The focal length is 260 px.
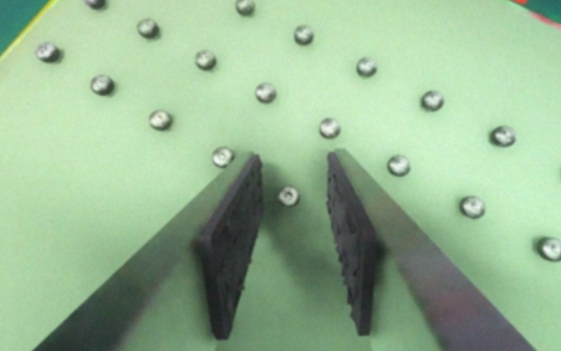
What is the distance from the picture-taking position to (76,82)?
4.79 inches

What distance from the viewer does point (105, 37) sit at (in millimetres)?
124

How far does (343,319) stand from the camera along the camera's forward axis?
9.4 cm

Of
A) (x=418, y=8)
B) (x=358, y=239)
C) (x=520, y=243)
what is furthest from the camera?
(x=418, y=8)

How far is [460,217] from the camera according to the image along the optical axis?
0.095 metres

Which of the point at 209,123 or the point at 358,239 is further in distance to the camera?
the point at 209,123

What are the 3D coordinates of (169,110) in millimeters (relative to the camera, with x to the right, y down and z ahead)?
(-46, -28, 115)

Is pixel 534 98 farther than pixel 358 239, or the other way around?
pixel 534 98

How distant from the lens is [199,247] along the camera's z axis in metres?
0.043

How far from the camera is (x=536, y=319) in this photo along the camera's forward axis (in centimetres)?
8.7

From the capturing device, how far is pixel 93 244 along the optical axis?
0.108 metres

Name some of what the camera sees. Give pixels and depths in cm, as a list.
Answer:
- small silver cylinder (551,249): 8.6 cm

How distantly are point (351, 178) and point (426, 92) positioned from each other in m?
0.074

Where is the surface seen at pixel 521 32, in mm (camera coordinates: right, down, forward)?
(109, -65, 105)

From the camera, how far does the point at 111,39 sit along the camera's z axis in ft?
0.407

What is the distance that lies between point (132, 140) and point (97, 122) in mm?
18

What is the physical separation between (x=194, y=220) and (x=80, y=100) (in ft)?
0.363

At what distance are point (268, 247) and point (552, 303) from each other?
0.348 ft
